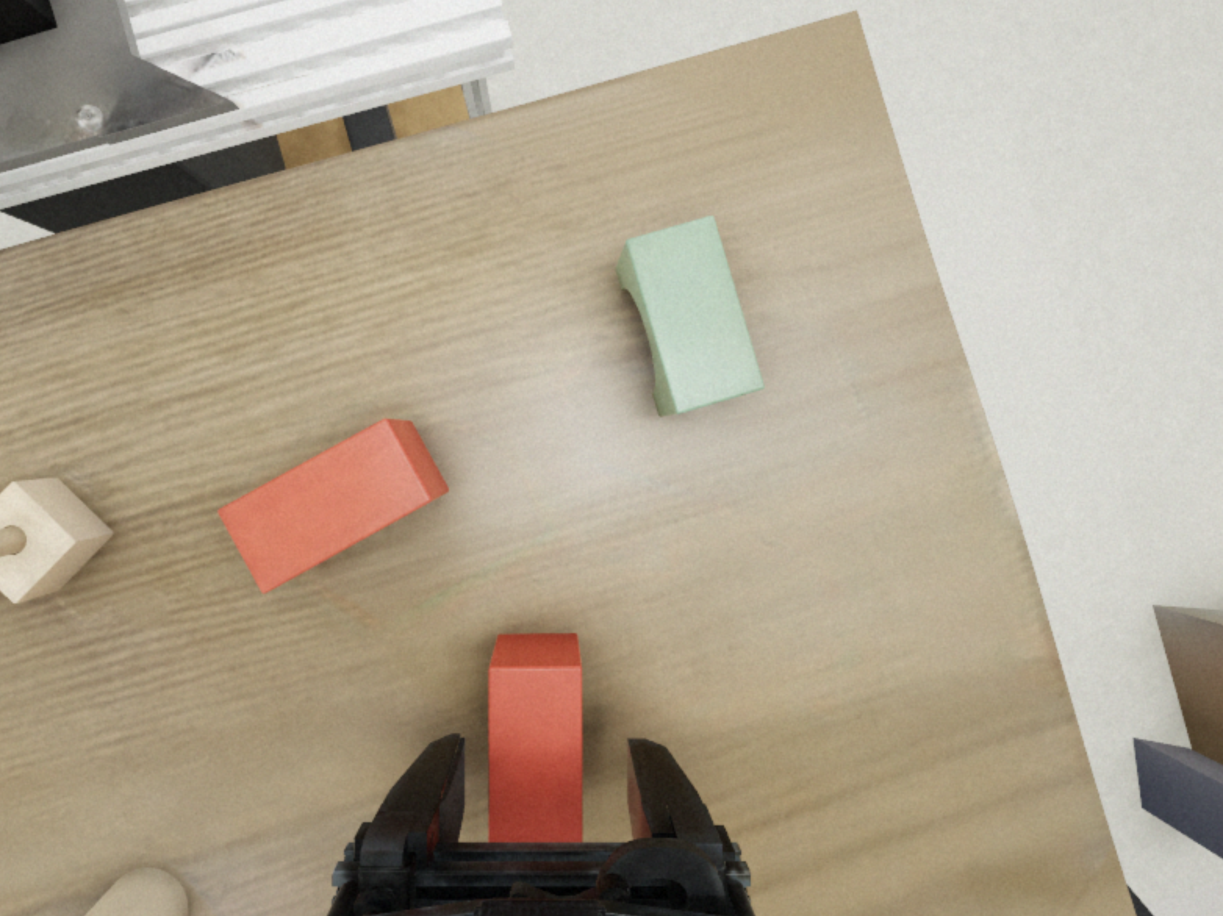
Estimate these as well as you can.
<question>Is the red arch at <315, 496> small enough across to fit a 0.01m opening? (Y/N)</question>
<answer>N</answer>
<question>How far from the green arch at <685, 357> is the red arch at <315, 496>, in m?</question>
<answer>0.126m</answer>
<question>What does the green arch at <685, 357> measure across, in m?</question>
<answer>0.031m</answer>
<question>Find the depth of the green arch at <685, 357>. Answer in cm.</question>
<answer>17.3cm</answer>
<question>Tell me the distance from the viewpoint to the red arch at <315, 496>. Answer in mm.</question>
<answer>168mm</answer>
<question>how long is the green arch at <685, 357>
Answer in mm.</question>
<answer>59mm</answer>
